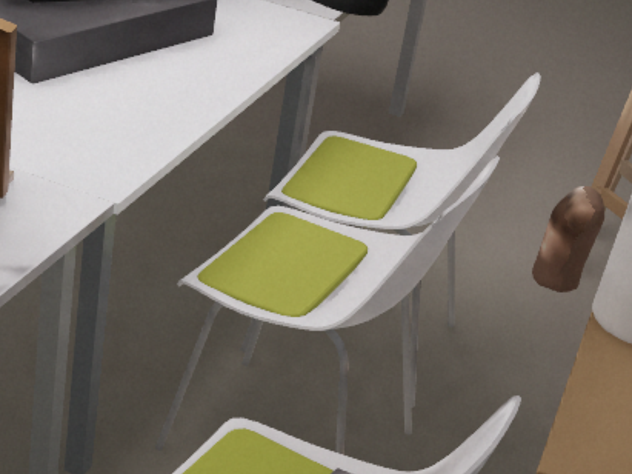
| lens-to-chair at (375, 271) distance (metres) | 3.1 |
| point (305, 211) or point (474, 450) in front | point (474, 450) |
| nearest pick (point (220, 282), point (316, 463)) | point (316, 463) |
